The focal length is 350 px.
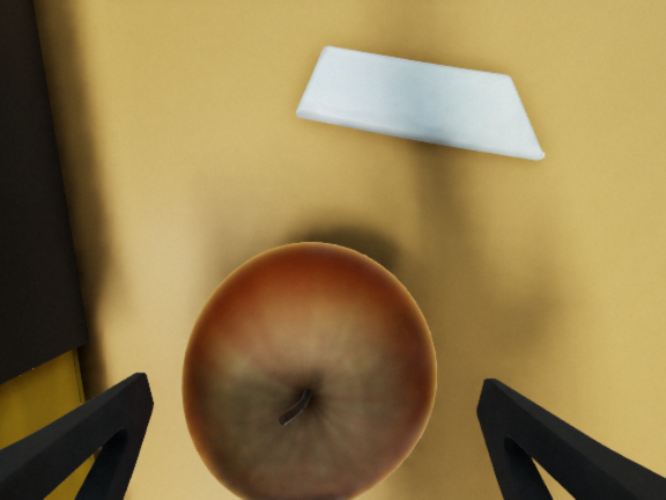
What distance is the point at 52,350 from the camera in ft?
0.42

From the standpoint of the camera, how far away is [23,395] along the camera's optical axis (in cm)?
11.9

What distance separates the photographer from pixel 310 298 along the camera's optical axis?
9.0 cm

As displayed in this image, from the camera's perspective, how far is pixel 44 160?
13.6 cm

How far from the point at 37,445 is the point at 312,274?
0.07m

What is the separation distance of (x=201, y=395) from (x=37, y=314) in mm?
87

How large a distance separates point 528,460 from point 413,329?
0.137 feet

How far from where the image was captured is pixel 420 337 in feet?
0.33

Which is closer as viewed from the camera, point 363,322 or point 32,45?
point 363,322

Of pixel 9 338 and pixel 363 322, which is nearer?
pixel 363 322

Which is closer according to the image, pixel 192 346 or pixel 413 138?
pixel 192 346

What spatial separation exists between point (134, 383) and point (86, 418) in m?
0.02

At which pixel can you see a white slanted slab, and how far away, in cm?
(448,109), 14.6 cm

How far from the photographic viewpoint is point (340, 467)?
3.45 inches

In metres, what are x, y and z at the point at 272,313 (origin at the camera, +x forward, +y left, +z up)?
(0.088, 0.016, -0.016)

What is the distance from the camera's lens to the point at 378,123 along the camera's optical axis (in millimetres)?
145

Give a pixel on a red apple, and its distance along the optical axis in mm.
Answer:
[320,357], 89 mm

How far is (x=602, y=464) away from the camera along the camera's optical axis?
0.221 ft

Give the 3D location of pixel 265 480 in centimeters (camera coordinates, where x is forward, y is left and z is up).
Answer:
(8.6, 1.7, -5.7)
